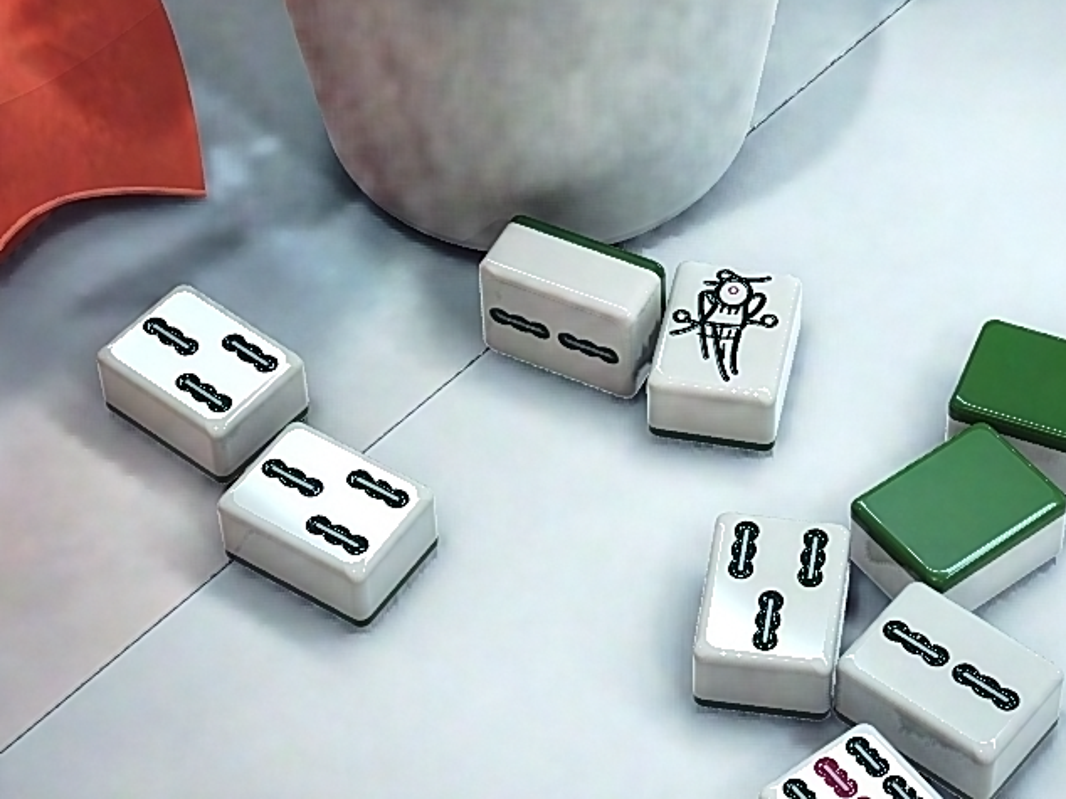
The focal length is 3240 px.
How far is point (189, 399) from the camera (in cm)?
81.1
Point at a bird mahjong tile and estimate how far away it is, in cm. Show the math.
Position in the image: (710, 330)
Edges: (710, 443), (737, 267)
Size in the image = √((737 - 710)² + (443 - 267)²) = 178 px
Actual size ≈ 4.7 cm
Distance = focal length × actual size / size in the image = 3240 × 4.7 / 178 = 85.6 cm
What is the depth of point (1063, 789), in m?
0.755
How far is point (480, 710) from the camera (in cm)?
77.3
